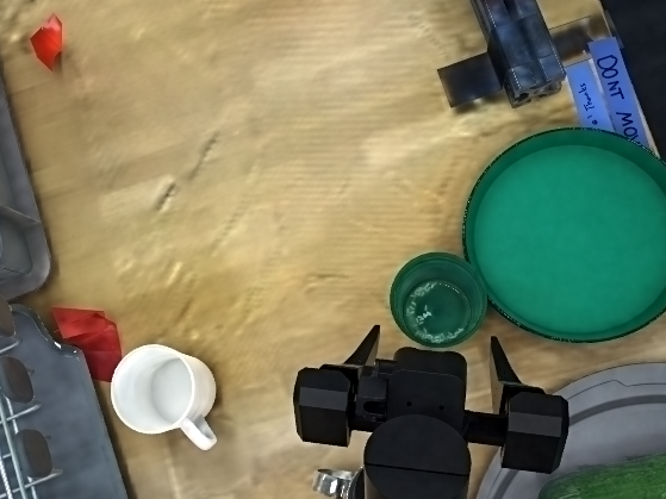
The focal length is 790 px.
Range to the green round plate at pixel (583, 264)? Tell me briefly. The depth is 0.680 metres.
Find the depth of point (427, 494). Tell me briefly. Roughly 0.407 metres from the viewpoint.
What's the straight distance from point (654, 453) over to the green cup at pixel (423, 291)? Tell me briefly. Approximately 0.228 metres.
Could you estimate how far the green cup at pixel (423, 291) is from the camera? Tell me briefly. Approximately 0.703 metres.
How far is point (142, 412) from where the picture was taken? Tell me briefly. That's 0.676 metres.
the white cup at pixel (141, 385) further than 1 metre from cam No
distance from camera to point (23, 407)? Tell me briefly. Roughly 0.707 metres.
